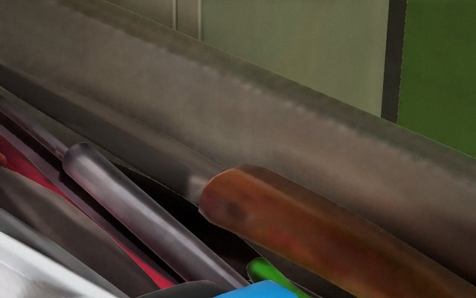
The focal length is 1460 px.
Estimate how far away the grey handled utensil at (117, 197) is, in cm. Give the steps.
Physical size ≈ 1.4 cm
Opposite edges: (107, 210), (132, 181)
Apparent size = √((132 − 107)² + (210 − 181)²) = 38 px
Distance = focal length × physical size ÷ apparent size = 1460 × 1.4 ÷ 38 = 53.8 cm
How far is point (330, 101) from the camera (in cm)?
51.4
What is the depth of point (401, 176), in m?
0.489
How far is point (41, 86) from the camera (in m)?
0.576
